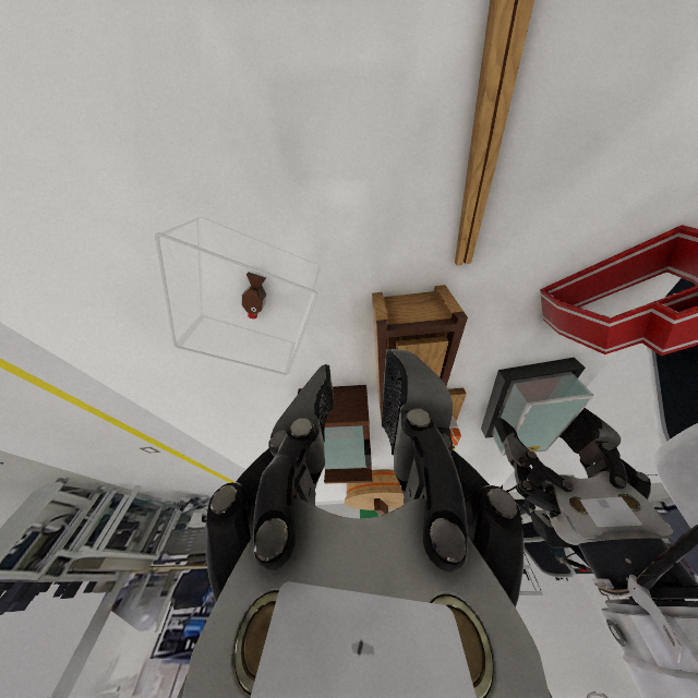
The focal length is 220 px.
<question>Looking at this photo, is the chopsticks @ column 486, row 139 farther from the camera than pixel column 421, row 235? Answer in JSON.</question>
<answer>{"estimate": false}</answer>
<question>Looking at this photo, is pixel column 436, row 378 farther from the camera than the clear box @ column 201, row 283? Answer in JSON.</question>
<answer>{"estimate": false}</answer>
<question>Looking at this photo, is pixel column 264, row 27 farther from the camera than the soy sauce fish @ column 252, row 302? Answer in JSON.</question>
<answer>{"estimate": false}</answer>
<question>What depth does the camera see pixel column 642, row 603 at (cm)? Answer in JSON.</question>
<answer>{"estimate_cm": 14}</answer>
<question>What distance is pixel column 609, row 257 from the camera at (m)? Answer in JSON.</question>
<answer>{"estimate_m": 0.16}</answer>
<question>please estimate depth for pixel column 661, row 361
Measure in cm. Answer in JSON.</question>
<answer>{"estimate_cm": 44}</answer>
